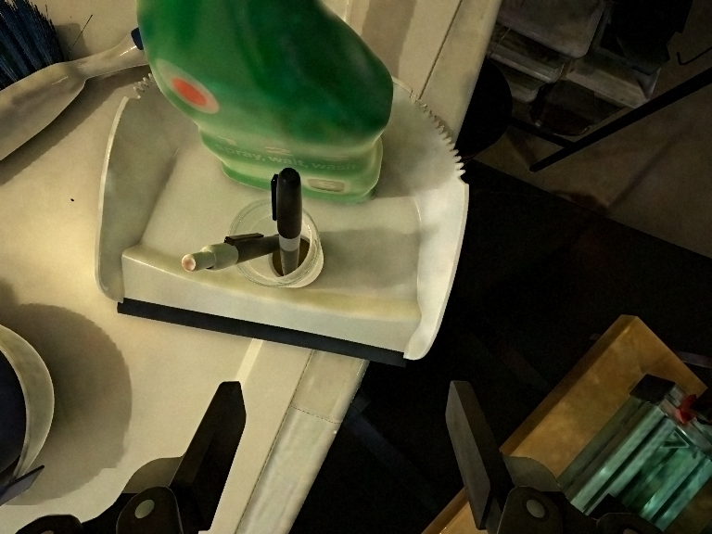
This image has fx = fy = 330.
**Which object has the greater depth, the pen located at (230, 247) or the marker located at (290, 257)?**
The marker

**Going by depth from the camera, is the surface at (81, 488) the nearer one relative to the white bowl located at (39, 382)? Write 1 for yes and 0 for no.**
0

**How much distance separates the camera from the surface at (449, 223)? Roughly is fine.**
Approx. 10 in

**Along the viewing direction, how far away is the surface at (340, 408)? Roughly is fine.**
Approx. 10 in

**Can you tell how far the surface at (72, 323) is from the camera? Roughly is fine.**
Approx. 10 in

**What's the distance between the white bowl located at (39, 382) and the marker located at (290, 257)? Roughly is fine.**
Approx. 7 in

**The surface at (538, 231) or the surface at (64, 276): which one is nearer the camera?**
The surface at (64, 276)

